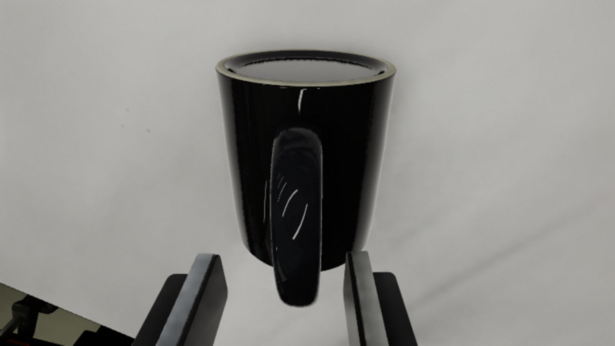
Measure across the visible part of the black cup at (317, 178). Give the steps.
Actual size ≈ 7.2 cm
Edge pixels: (230, 178), (379, 178)
Size in the image = 379 - 230 = 149 px
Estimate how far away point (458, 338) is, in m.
0.303
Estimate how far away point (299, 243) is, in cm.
8.1
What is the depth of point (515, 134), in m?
0.183
